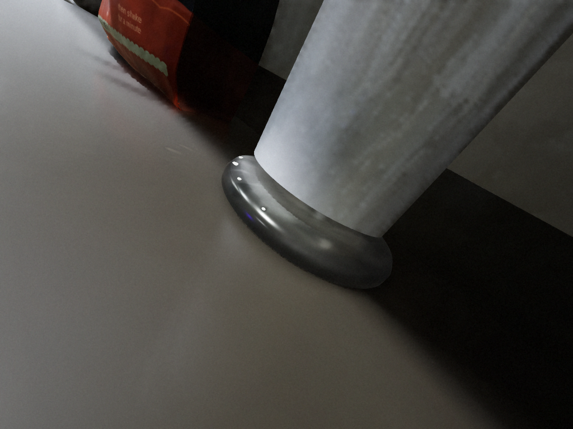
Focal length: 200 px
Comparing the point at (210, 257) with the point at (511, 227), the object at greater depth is the point at (511, 227).
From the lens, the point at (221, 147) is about 21.9 cm away.
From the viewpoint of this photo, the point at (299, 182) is 12.3 cm away.
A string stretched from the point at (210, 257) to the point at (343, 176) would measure 8.2 cm.
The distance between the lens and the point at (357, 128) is 10.4 cm.
